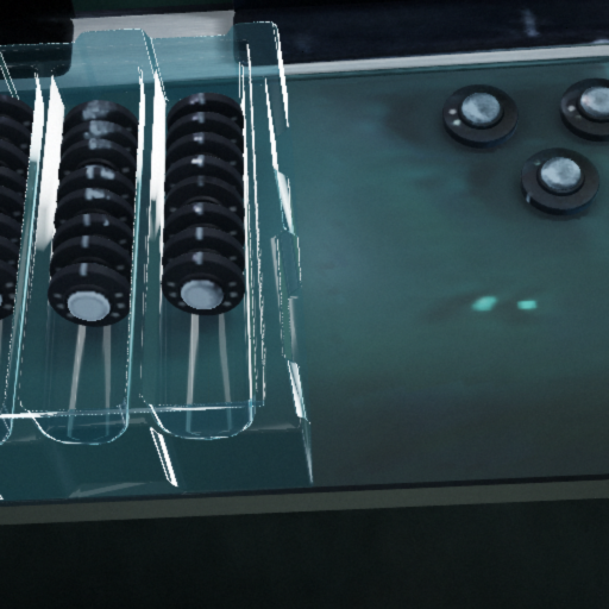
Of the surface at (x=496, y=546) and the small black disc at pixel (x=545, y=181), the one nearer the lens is the small black disc at pixel (x=545, y=181).
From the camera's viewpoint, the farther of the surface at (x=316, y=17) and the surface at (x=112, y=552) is the surface at (x=112, y=552).
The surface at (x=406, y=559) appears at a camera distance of 1.3 m.
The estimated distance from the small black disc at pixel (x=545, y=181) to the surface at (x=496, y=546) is 0.8 m.
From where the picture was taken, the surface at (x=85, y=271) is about 0.5 m away.
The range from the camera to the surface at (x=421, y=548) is 1.3 m.
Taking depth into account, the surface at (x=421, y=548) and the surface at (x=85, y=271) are 0.8 m apart.
